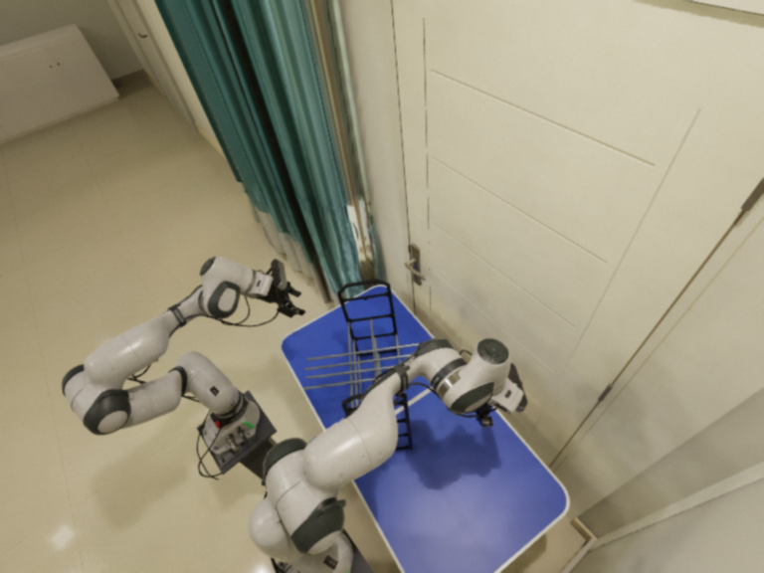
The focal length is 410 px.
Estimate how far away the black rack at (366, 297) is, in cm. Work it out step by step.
Physical span ≈ 18.3 cm
Edges: (345, 318), (393, 311)
Apparent span = sqrt((393 - 345)^2 + (318 - 311)^2) = 49 px
Depth = focal length * physical span / apparent span = 410 * 18.3 / 49 = 153.1 cm
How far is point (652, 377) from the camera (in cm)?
101.3
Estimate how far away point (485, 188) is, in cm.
114.8
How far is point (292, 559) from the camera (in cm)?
88.5
